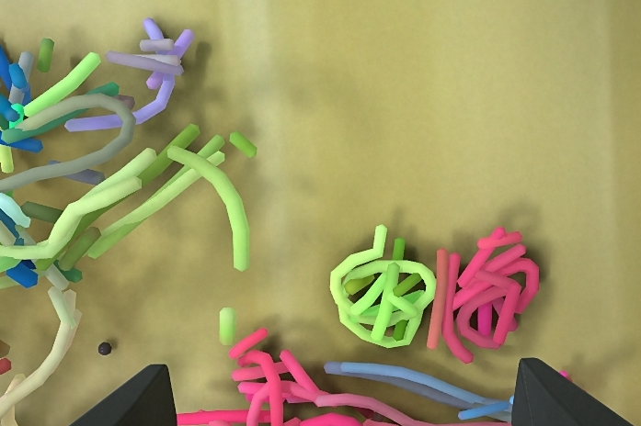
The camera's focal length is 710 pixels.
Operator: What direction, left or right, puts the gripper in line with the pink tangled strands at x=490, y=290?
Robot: It's right for the pink tangled strands at x=490, y=290.
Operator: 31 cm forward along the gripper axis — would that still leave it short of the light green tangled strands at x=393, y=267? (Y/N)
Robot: N
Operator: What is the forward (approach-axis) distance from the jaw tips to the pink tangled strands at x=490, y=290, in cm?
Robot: It's 13.9 cm.
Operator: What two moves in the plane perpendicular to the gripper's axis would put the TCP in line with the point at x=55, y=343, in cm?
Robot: In the gripper frame, pointing the fingers straight at the point at x=55, y=343 calls for a shift of 10.1 cm to the left and 7.6 cm down.
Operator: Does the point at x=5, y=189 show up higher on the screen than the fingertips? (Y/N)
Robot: Y.
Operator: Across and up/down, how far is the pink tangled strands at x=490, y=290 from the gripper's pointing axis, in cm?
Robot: It's 5.8 cm to the right and 7.5 cm down.
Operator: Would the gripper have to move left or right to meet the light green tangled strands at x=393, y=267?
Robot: Confirmed: right.
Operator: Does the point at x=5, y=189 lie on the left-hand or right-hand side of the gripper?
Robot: It's left for the point at x=5, y=189.
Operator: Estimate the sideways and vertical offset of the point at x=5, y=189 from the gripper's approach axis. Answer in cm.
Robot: The in-plane displacement from the gripper axis to the point at x=5, y=189 amounts to 10.9 cm to the left and 2.1 cm down.
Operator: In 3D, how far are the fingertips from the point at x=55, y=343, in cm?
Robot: approx 16.7 cm
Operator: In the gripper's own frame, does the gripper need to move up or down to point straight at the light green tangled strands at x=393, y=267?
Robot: In the gripper frame, pointing straight at the light green tangled strands at x=393, y=267 requires the gripper to move down.
